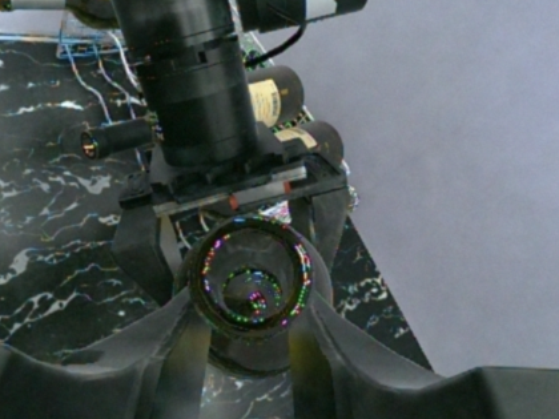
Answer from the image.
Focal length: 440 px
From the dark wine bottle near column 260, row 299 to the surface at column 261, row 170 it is 16.1 centimeters.
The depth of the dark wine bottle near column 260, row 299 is 35.3 centimeters.
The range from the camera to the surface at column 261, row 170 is 22.3 centimeters.
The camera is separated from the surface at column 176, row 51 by 21.7 centimeters.
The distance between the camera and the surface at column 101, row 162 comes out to 57.2 centimeters.
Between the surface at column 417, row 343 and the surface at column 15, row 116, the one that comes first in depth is the surface at column 15, row 116.
